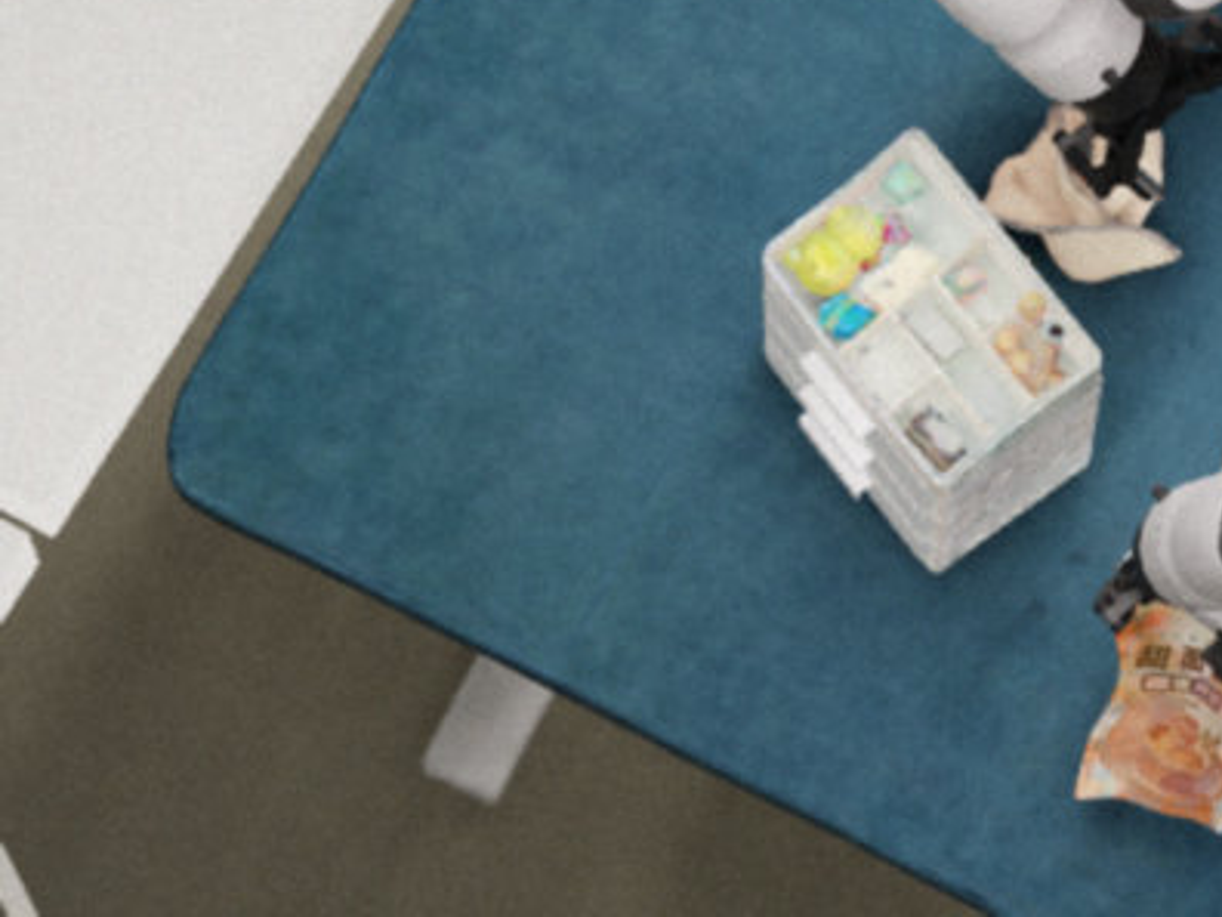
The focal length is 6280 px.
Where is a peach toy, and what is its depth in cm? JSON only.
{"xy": [1029, 344], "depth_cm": 422.0}
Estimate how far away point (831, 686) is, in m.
4.382
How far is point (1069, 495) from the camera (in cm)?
444.0
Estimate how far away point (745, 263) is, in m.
4.479
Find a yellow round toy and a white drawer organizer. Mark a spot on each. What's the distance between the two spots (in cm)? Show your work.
Yellow round toy: at (847, 245), depth: about 422.5 cm
White drawer organizer: at (942, 529), depth: about 430.7 cm
Offset in the image plane: about 20.5 cm
Depth offset = 430.7 - 422.5 = 8.2 cm
Straight-line distance = sqrt(offset in the image plane^2 + depth offset^2) = sqrt(20.5^2 + 8.2^2) = 22.1 cm
